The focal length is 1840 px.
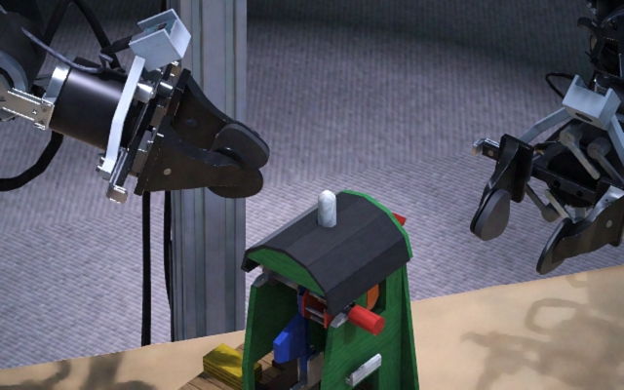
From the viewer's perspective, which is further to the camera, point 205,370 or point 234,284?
point 234,284

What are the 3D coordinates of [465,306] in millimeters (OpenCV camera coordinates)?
(139, 101, 1666)

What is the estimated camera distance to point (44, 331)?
110.20 inches

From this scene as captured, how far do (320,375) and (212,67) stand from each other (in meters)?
0.342

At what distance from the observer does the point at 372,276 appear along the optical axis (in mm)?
1364

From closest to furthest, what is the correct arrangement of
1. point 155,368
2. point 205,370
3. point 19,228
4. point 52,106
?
1. point 52,106
2. point 205,370
3. point 155,368
4. point 19,228

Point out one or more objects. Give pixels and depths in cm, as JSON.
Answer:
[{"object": "mill cap", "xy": [356, 256], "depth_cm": 135.6}, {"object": "blue bar", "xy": [286, 344], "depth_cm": 138.4}]

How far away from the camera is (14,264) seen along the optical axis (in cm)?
294.5

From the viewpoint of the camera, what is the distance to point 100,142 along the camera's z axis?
4.316ft

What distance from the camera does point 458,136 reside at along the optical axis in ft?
10.626

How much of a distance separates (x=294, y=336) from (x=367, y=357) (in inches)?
2.34

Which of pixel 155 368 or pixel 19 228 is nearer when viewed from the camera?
pixel 155 368

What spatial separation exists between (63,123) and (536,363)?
0.510 metres

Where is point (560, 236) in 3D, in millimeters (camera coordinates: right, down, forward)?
(184, 31, 1363)

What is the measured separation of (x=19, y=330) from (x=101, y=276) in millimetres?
176

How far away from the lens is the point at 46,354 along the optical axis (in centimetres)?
275.4

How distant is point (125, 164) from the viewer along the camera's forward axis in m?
1.289

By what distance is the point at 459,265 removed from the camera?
9.578 ft
